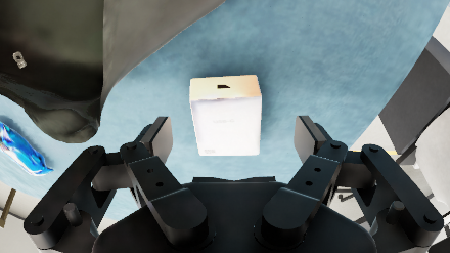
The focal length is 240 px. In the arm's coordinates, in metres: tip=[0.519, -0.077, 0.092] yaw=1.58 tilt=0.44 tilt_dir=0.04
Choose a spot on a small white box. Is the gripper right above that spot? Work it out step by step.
Small white box: pixel (213, 113)
Where the gripper would land: (232, 100)
Offset right in the picture ≈ -0.014 m
Offset up in the picture ≈ -0.014 m
Picture right, in the arm's axes = (cos(yaw), sin(yaw)) = (cos(1.58), sin(1.58)) = (-0.009, 1.000)
Picture up, in the arm's axes = (-sin(yaw), cos(yaw)) = (-1.000, -0.009)
Move = offset right · picture right + offset up · picture up = -0.014 · (-0.009, 1.000) + (-0.014) · (-1.000, -0.009) = (0.014, -0.014) m
Target = tip + move = (0.519, -0.077) + (0.014, -0.014) = (0.533, -0.091) m
Length of the move = √(0.014² + (-0.014)²) = 0.01980 m
Lined up (within 0.02 m)? 0.01980 < 0.02, so yes
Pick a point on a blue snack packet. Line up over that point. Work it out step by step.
Blue snack packet: pixel (21, 154)
Where the gripper would land: (232, 100)
Offset right in the picture ≈ -0.294 m
Offset up in the picture ≈ -0.101 m
Picture right, in the arm's axes = (cos(yaw), sin(yaw)) = (cos(1.58), sin(1.58)) = (-0.009, 1.000)
Picture up, in the arm's axes = (-sin(yaw), cos(yaw)) = (-1.000, -0.009)
Move = offset right · picture right + offset up · picture up = -0.294 · (-0.009, 1.000) + (-0.101) · (-1.000, -0.009) = (0.104, -0.293) m
Target = tip + move = (0.519, -0.077) + (0.104, -0.293) = (0.623, -0.370) m
Length of the move = √(0.104² + (-0.293)²) = 0.311 m
Already lined up (within 0.02 m)? 0.311 ≥ 0.02, so no
